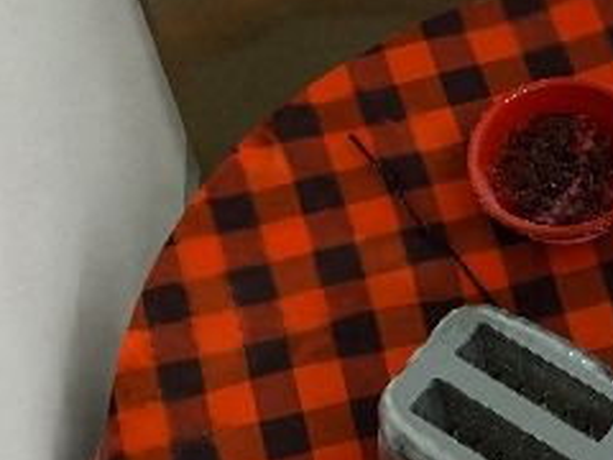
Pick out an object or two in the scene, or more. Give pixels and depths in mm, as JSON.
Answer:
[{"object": "silver toaster", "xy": [517, 415], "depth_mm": 1677}]

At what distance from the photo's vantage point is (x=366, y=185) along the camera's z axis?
203.2cm

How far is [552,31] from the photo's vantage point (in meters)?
2.09

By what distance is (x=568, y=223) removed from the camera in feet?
6.38

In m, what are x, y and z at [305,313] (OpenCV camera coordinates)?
(-0.001, 0.074, 1.971)

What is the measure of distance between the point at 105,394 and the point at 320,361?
413mm

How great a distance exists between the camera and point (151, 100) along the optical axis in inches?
105.41

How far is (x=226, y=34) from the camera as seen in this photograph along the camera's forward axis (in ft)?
8.74

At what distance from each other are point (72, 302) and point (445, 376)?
0.57 m

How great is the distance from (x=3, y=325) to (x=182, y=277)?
0.19 m

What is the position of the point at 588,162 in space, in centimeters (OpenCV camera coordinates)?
(25.1, -6.0, 197.8)

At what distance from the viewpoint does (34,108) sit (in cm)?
207.7

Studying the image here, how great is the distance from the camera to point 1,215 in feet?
6.30

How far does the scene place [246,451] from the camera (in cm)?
190.5
